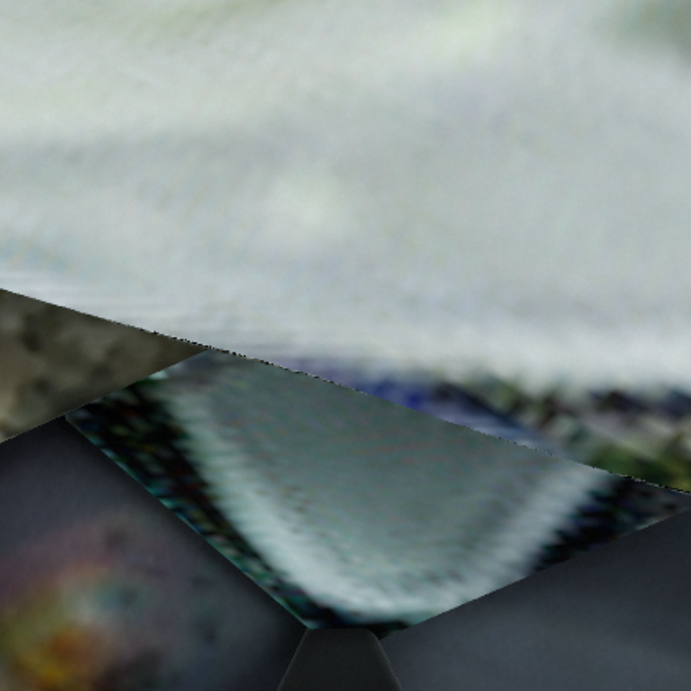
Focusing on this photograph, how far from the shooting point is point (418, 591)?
98 millimetres

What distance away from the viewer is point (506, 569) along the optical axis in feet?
0.317

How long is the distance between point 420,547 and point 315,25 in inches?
2.31

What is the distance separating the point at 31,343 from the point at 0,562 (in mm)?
35

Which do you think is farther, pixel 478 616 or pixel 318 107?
pixel 478 616

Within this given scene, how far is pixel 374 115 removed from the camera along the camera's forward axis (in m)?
0.048

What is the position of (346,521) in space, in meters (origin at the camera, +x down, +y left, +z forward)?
(0.017, 0.000, 0.095)

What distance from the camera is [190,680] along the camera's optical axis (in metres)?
0.112

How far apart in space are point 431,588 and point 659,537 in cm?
2.7

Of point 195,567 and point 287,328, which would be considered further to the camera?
point 195,567

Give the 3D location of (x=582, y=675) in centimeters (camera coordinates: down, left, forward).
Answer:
(3.7, -2.7, 11.2)

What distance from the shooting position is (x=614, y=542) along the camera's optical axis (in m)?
0.107

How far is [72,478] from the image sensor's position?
10.5cm

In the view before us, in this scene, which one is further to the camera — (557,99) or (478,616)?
(478,616)

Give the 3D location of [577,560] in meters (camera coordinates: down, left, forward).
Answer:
(0.023, -0.025, 0.107)

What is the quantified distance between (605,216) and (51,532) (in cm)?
8.0

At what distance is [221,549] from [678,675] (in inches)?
2.14

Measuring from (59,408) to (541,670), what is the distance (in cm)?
6.2

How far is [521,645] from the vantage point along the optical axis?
0.362 feet

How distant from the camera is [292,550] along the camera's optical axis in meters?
0.096

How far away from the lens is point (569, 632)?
0.361 feet
